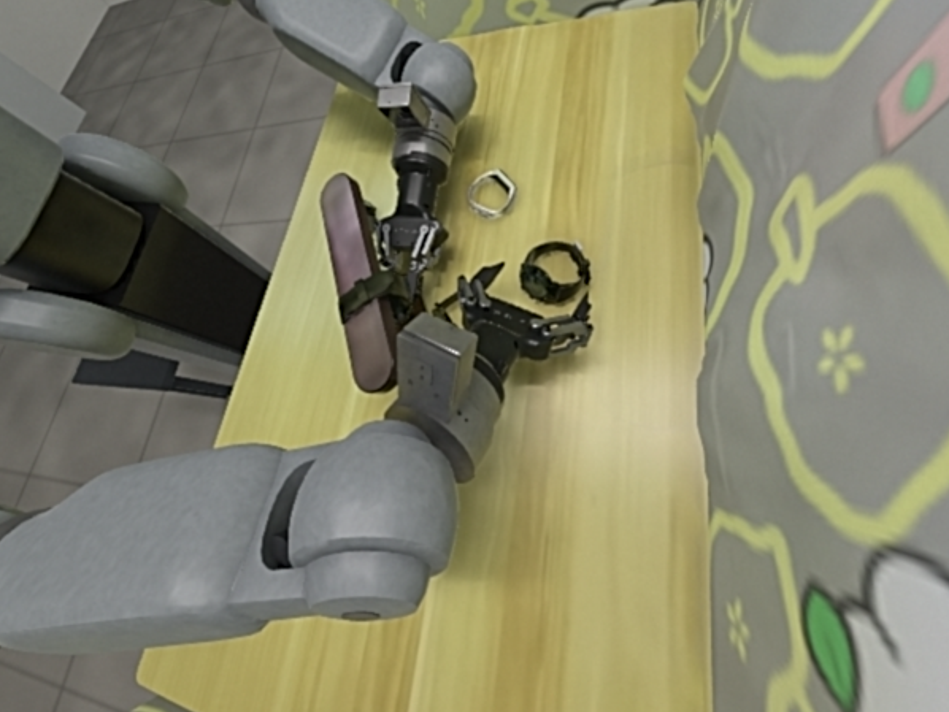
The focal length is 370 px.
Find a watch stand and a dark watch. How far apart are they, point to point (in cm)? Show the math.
Watch stand: at (340, 197), depth ~ 38.6 cm
Dark watch: at (538, 281), depth ~ 42.0 cm
Gap across the image ~ 23.2 cm
Depth gap = 42.0 - 38.6 = 3.4 cm
Distance = sqrt(gap across the image**2 + depth gap**2) = sqrt(23.2**2 + 3.4**2) = 23.4 cm
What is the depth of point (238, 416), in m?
0.509
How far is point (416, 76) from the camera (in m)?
0.432
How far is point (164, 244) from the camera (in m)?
0.510
